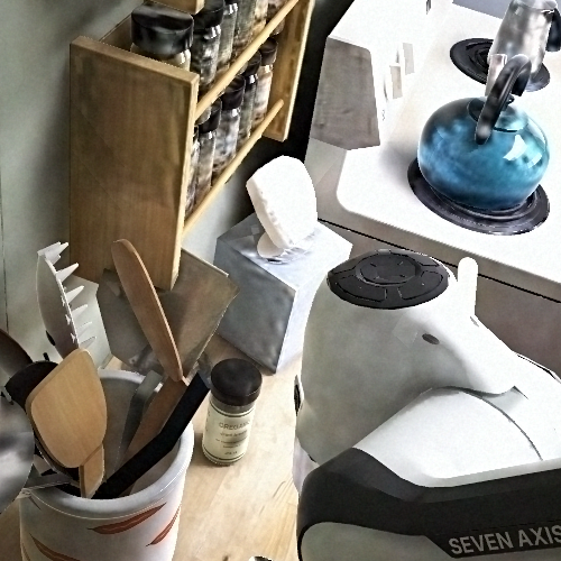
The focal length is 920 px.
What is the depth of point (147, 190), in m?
0.74
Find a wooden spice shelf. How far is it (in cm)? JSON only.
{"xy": [111, 111], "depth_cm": 70.1}
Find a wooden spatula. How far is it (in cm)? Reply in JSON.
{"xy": [70, 437], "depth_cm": 63.9}
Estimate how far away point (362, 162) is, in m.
1.38
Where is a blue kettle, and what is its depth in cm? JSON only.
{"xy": [505, 166], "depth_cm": 127.9}
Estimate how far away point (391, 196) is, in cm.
133.7
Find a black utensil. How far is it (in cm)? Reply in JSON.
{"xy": [164, 447], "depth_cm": 73.5}
